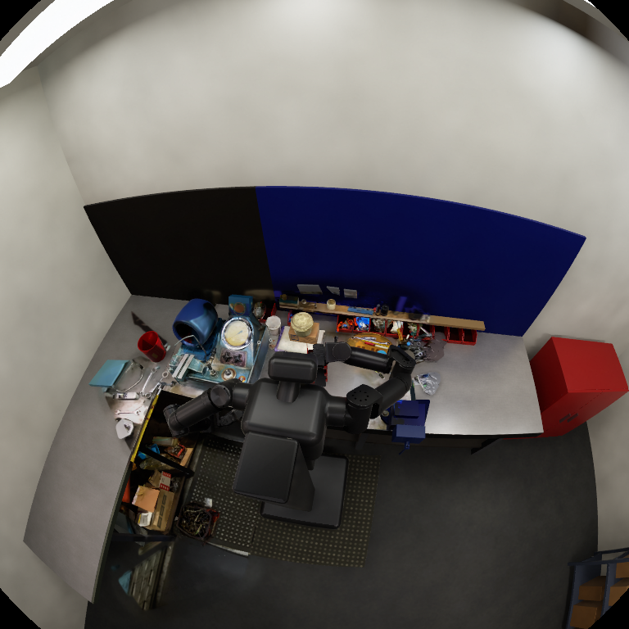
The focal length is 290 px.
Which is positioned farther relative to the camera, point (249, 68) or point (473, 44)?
point (249, 68)

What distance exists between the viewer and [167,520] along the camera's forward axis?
5.354 ft

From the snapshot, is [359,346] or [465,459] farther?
[465,459]

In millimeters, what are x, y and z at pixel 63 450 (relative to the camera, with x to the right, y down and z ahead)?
(-1669, 901, 1237)

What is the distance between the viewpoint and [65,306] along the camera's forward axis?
1441 millimetres

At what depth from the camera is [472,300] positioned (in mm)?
1566

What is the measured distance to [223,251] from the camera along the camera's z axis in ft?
5.301

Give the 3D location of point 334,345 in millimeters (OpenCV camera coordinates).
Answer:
(76, 116, 1082)

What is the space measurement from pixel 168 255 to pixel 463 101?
1.859 m

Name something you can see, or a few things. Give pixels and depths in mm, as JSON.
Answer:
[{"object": "red bucket", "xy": [147, 342], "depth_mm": 1701}]

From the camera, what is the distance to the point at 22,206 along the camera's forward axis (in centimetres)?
95.8

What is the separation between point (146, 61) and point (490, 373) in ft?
8.360

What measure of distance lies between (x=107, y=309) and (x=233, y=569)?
7.364ft

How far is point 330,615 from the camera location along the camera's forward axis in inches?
49.27

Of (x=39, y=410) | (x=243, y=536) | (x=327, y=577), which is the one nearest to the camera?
(x=39, y=410)

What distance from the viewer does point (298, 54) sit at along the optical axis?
78.2cm

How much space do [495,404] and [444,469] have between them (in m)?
0.918

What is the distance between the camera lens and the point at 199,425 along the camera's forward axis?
1143mm
